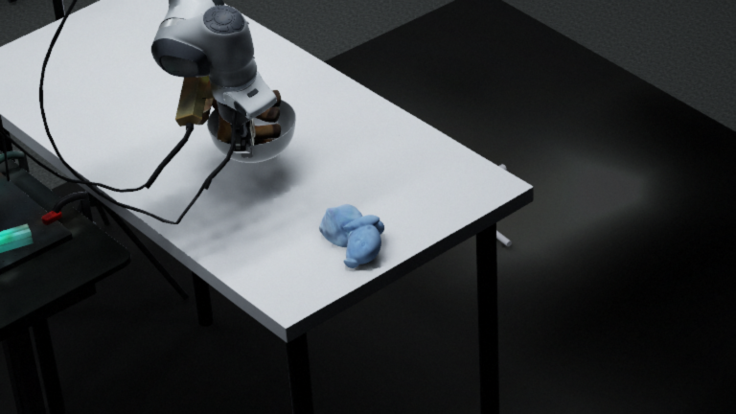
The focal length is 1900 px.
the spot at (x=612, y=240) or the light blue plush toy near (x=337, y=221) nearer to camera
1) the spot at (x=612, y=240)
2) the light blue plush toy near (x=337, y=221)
2

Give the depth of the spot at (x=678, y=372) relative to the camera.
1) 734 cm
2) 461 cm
2

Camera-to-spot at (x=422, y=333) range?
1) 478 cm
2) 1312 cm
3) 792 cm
1

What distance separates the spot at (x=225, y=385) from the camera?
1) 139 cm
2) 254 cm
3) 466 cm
3

